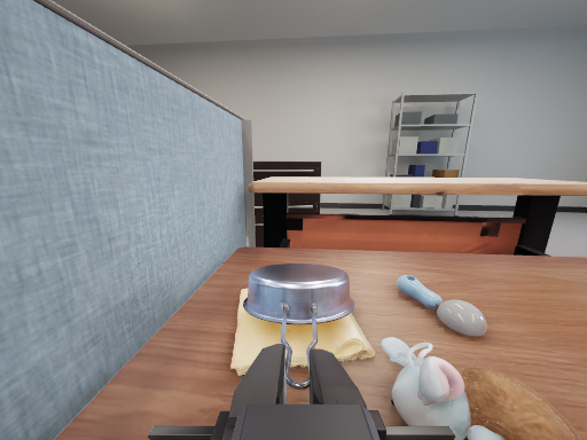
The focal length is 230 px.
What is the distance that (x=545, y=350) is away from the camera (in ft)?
0.578

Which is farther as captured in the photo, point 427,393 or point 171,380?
point 171,380

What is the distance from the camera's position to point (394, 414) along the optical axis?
130mm

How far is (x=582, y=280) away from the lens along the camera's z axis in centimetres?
28.5

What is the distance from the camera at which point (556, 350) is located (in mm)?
176

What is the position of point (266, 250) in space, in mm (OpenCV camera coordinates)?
(-45, 51, 382)

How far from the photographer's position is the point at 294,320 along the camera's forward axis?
0.160 metres

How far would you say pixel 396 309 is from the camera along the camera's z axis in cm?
22.5

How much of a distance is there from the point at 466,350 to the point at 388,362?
0.218 ft

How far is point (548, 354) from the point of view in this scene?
0.172 metres

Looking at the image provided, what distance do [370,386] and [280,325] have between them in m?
0.079

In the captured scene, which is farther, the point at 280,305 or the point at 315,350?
the point at 280,305

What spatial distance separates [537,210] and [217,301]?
0.604 metres

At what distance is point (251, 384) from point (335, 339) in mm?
109

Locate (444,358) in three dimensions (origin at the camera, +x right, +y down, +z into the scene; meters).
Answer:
(0.112, 0.103, 0.169)

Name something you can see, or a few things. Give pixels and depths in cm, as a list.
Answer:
- blue grey utensil (475, 322): 18.8 cm
- silver metal pan (315, 292): 16.3 cm

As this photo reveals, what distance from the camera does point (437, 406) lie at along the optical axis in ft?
0.353

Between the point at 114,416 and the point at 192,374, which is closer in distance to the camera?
the point at 114,416
